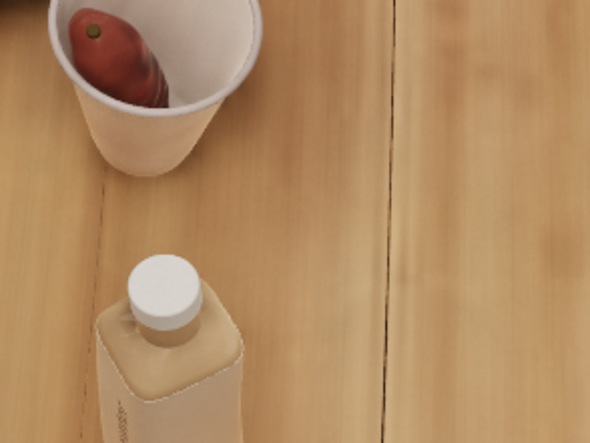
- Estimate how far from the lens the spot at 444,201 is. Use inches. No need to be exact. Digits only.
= 46
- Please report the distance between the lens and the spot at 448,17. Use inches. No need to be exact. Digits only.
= 48
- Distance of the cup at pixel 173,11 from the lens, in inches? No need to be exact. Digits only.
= 44
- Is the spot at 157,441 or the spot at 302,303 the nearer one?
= spot at 157,441
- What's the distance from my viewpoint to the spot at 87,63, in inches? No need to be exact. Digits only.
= 41
